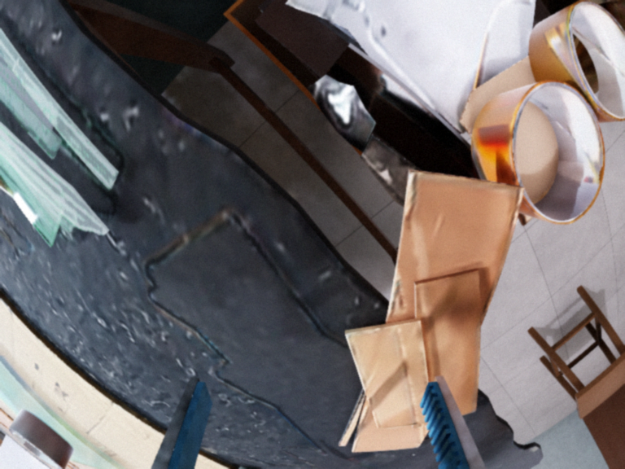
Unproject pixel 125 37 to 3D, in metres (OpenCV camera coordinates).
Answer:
(-0.251, -0.265, 0.296)

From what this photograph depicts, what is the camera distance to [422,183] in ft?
0.407

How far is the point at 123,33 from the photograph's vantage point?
285 millimetres

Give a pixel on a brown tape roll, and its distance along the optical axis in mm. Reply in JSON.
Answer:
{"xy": [49, 444], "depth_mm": 223}

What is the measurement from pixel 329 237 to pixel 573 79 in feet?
2.887

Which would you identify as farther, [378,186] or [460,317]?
[378,186]

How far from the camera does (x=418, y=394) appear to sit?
0.173 metres

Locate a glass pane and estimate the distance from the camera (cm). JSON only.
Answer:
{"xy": [24, 400], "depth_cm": 21.9}

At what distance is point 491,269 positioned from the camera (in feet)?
0.462

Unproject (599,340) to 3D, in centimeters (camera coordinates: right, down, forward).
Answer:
(146.5, 54.3, 99.8)

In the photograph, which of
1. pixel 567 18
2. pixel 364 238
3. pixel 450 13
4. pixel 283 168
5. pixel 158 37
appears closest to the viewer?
pixel 567 18

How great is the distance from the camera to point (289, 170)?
89.9 cm

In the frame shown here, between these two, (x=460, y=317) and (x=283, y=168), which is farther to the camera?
(x=283, y=168)

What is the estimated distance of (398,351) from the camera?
0.157 metres

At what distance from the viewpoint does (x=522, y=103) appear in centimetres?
12.1

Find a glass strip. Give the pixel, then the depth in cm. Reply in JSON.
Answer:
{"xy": [35, 88], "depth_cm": 10.2}

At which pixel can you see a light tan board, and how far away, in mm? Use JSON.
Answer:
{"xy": [401, 350], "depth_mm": 157}

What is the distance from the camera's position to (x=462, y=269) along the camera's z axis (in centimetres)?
14.1

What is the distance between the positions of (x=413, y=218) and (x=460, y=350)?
3.71 inches

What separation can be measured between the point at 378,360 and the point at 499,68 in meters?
0.210

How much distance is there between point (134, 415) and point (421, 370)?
24.9 cm
